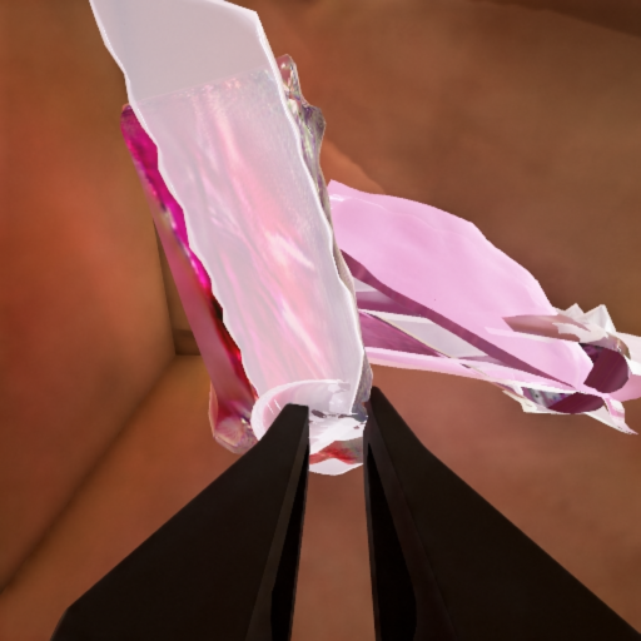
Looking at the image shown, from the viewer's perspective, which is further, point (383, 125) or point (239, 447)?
point (383, 125)

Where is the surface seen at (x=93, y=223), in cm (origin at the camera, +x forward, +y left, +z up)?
(19.1, 10.3, 4.4)

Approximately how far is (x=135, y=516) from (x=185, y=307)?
0.385 feet

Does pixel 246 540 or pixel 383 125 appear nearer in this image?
pixel 246 540

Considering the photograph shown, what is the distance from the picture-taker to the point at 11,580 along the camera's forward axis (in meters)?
0.165

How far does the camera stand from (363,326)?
0.231m

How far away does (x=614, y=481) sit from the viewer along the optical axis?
199 millimetres

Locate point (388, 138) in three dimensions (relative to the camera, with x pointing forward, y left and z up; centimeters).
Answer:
(20.9, -3.4, 9.0)

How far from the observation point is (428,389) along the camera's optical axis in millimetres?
258

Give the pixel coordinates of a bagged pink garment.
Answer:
[247,110]

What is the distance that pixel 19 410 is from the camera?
0.158m

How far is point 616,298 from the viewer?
0.241 meters

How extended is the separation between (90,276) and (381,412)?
0.160m

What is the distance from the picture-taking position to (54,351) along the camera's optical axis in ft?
0.572

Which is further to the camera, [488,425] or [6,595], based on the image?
[488,425]

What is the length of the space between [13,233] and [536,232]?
237 millimetres

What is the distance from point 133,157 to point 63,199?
0.277ft

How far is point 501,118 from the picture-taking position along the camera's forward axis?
19.9 cm
